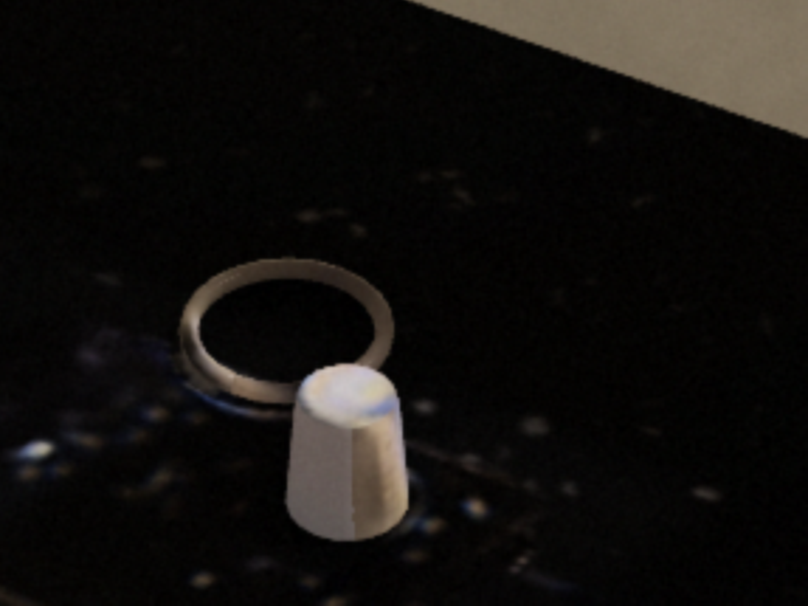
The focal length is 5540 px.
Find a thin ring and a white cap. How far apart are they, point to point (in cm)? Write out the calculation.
Thin ring: pixel (311, 266), depth ≈ 72.5 cm
White cap: pixel (333, 486), depth ≈ 68.2 cm
Difference across the image ≈ 2.6 cm
Depth difference = 72.5 - 68.2 = 4.3 cm
Straight-line distance = √(difference across the image² + depth difference²) = √(2.6² + 4.3²) = 5.0 cm
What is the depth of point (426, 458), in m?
0.70
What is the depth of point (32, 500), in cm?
69.5
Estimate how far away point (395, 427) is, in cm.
68.1
